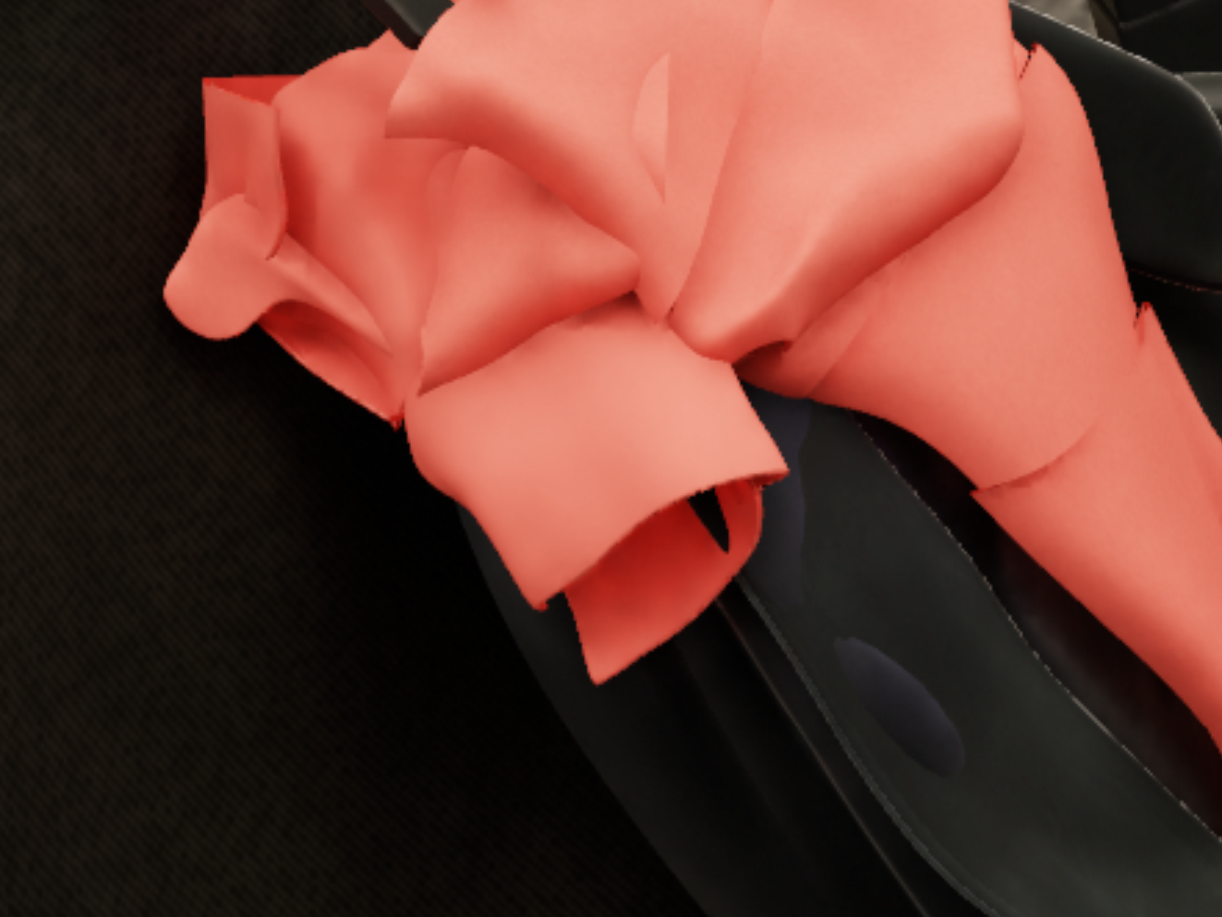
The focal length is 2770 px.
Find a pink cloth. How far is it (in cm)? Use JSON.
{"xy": [472, 295], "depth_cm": 73.2}
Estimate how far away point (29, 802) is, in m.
0.677
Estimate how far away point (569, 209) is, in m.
0.725
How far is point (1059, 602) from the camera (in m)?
0.761
